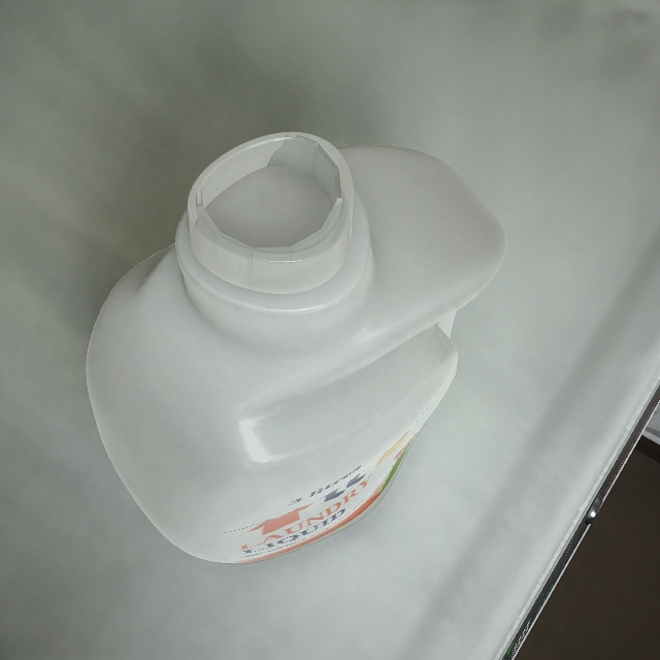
Measured point to point, the white laundry detergent jug at 262,376 and the point at 420,197 are 8.4 cm apart.
The camera is separated from the point at 249,549 by 44.1 cm.
From the lens, the white laundry detergent jug at 262,376 is about 32.7 cm away.
The camera sees the point at 451,192 at a depth of 36.1 cm.
The point at 380,407 lies at a distance from the point at 640,500 of about 145.6 cm.
In the depth comparison of the point at 451,217 and the point at 342,292, the closer one is the point at 342,292.
